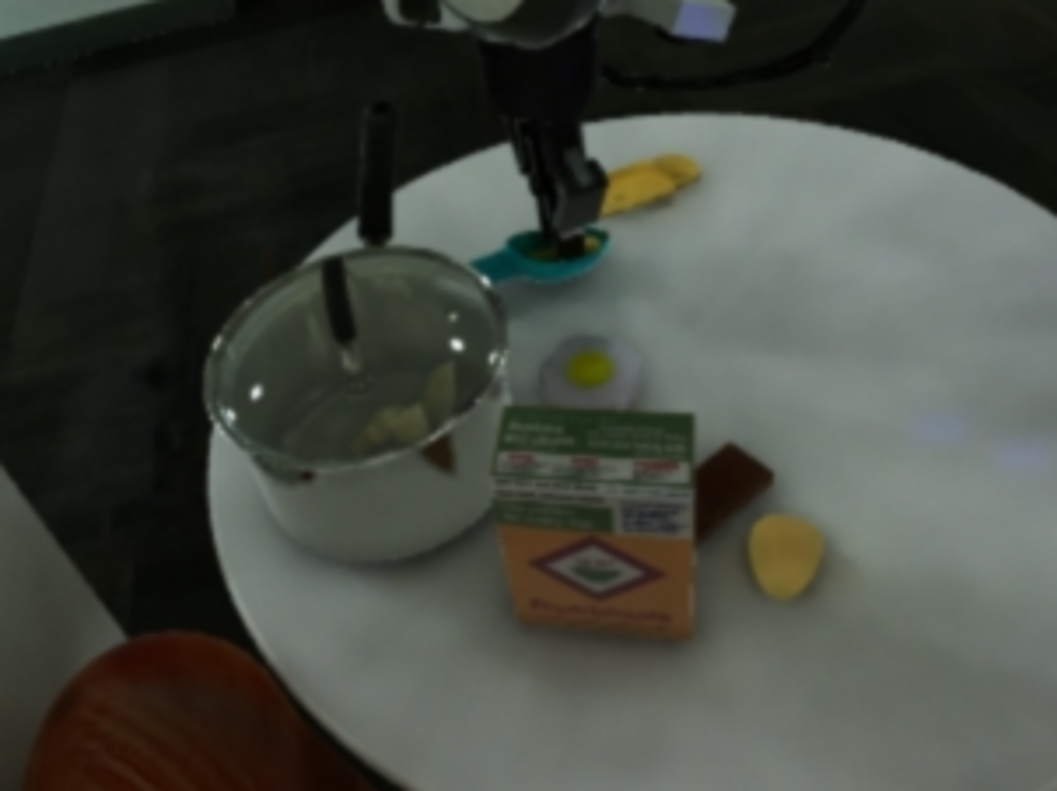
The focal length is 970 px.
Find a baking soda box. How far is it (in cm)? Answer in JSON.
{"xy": [568, 551], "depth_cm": 45.5}
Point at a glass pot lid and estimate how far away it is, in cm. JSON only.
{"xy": [379, 341], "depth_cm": 53.1}
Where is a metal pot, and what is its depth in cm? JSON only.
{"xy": [449, 460], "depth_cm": 51.8}
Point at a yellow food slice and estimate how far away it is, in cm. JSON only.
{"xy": [785, 544], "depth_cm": 51.0}
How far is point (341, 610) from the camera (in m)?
0.539
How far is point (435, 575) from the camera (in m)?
0.545
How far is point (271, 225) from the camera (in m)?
2.102
